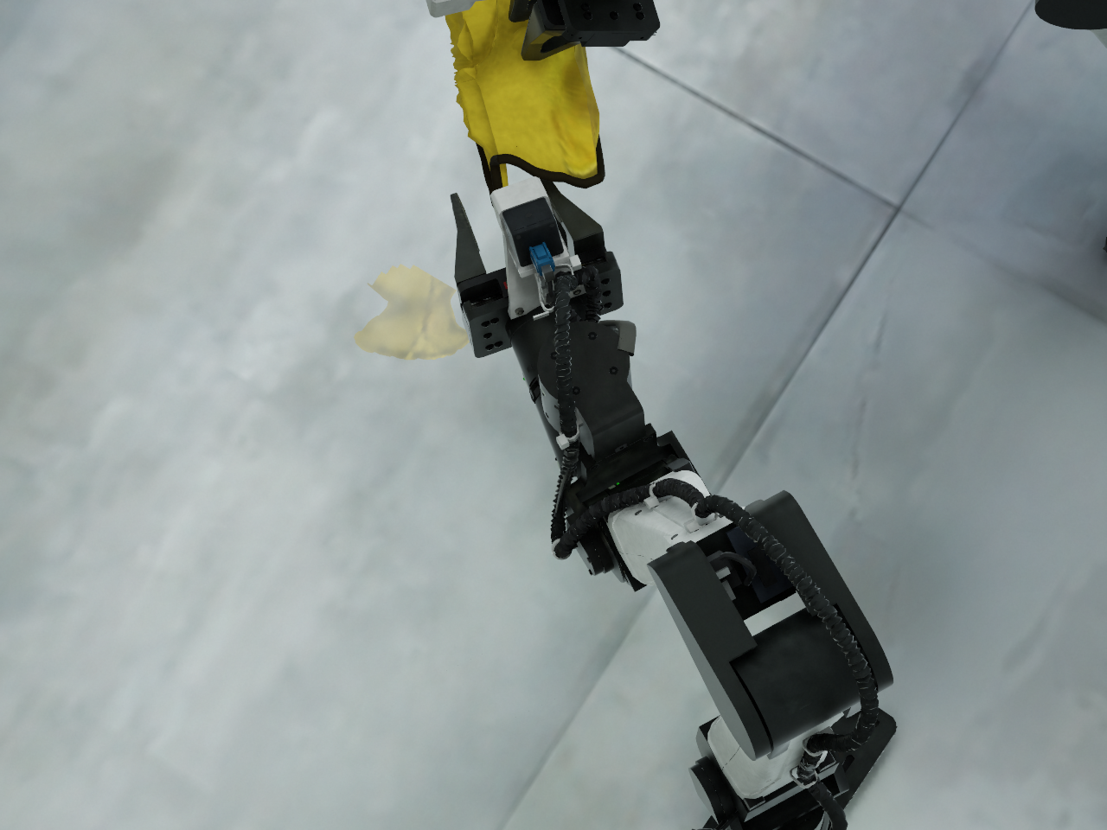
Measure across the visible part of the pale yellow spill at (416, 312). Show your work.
True span ≈ 6.5 cm
Opposite edges: (407, 359), (425, 272)
Span in pixels = sqrt((425 - 407)^2 + (359 - 272)^2) = 89 px
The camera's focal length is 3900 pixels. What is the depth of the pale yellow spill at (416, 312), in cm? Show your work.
Distance = focal length * true span / span in pixels = 3900 * 6.5 / 89 = 284.8 cm
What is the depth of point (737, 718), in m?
2.18
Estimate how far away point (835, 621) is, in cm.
213.1
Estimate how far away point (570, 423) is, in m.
2.34
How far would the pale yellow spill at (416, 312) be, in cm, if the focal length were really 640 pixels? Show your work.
Distance = focal length * true span / span in pixels = 640 * 6.5 / 89 = 46.7 cm
